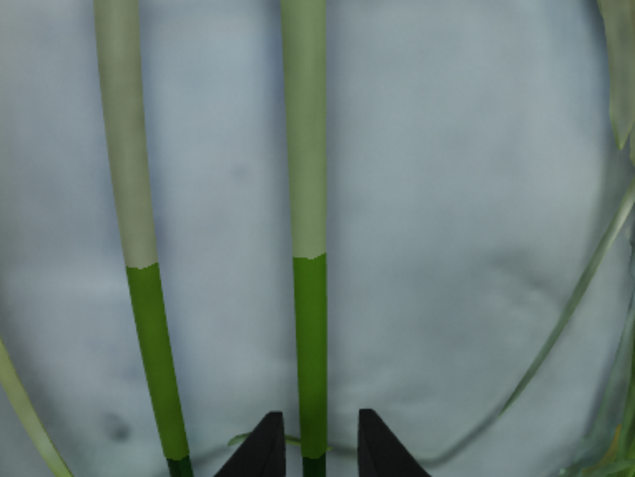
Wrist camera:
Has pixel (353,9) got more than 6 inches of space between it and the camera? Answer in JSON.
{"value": false}

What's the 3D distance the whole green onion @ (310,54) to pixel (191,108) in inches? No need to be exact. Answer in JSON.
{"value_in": 1}

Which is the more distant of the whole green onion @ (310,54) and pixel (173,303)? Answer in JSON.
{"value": "pixel (173,303)"}

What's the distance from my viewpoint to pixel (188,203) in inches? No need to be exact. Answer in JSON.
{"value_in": 4}

